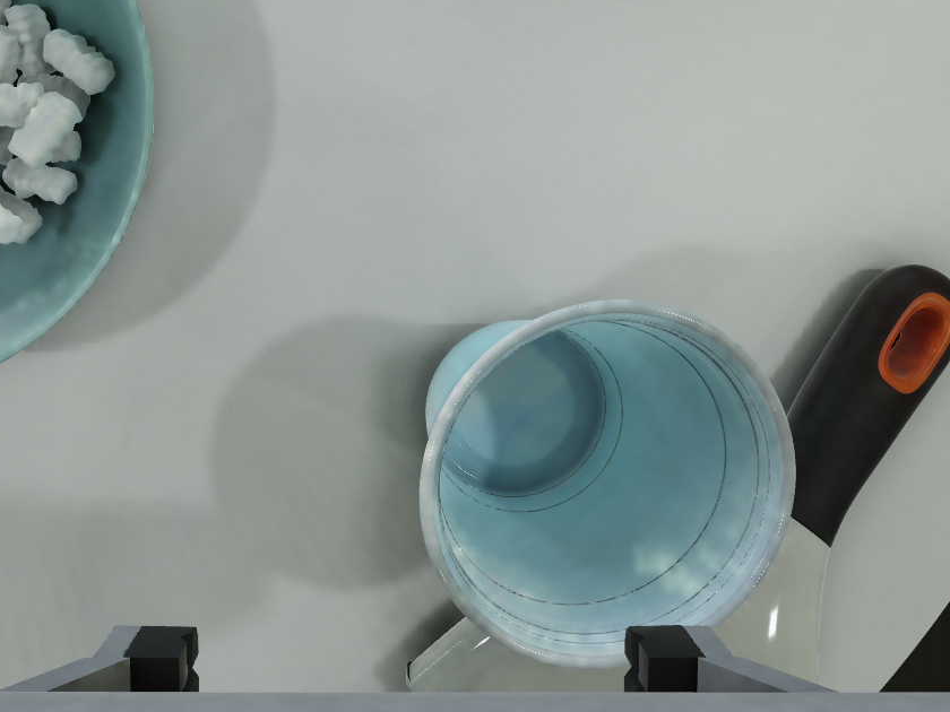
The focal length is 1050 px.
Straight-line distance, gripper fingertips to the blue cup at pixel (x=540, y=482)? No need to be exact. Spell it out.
Nineteen centimetres.
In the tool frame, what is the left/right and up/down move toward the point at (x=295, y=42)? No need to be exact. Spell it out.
Four centimetres to the left and fourteen centimetres up.
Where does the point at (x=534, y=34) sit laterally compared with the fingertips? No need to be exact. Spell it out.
Five centimetres to the right.
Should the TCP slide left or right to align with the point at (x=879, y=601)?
Right.
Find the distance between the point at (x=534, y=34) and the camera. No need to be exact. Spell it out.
Thirty-seven centimetres.
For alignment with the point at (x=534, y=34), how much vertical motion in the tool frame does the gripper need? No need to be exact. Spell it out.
Fifteen centimetres up.
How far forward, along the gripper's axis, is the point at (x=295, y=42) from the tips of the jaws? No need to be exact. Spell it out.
Eighteen centimetres.
